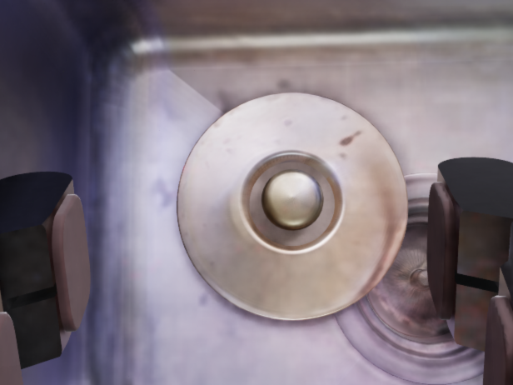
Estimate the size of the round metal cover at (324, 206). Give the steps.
Actual span ≈ 12.5 cm
Endpoints: (176, 206), (407, 206)
Apparent span = 407 − 176 = 231 px
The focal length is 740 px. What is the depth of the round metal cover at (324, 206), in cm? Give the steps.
Distance from the camera = focal length × actual span ÷ apparent span = 740 × 12.5 ÷ 231 = 40.0 cm
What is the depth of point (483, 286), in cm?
16.5
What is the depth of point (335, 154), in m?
0.398
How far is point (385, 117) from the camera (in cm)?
41.1
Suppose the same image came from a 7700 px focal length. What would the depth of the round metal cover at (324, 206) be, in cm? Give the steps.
Distance from the camera = focal length × actual span ÷ apparent span = 7700 × 12.5 ÷ 231 = 416.7 cm
